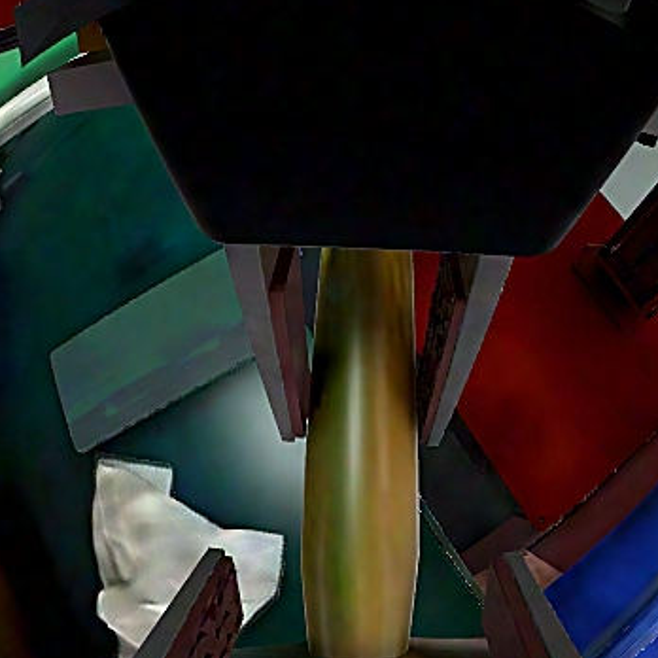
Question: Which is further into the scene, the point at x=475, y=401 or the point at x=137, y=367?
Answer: The point at x=475, y=401

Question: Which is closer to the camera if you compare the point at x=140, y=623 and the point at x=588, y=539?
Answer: The point at x=140, y=623

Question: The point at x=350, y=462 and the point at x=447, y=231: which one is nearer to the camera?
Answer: The point at x=447, y=231

